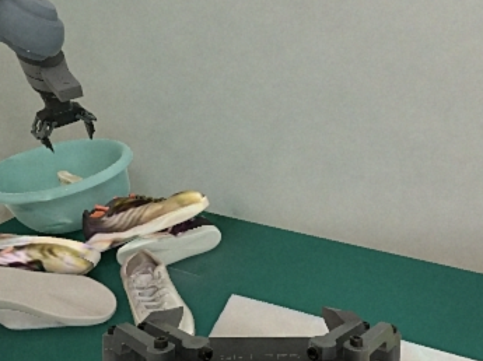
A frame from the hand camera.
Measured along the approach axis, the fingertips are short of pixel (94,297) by 325 millimeters.
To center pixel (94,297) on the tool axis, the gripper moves 288 millimeters to the left and 74 millimeters down.
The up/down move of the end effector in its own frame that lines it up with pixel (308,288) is 71 millimeters down.
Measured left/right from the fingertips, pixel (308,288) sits 126 millimeters to the right.
